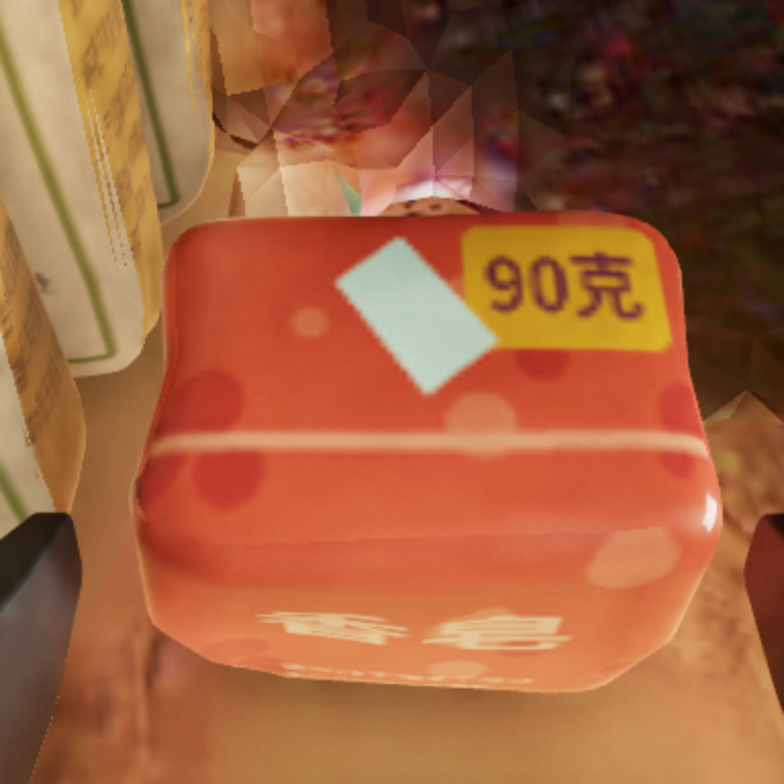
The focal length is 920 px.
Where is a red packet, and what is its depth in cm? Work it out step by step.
Position in the image: (550, 515)
Opposite edges: (143, 451), (710, 451)
Span in the image = 710 − 143 = 567 px
Actual span ≈ 6.1 cm
Depth = focal length × actual span / span in the image = 920 × 6.1 / 567 = 9.9 cm
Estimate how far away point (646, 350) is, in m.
0.105
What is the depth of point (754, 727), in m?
0.140
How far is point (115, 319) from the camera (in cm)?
15.5
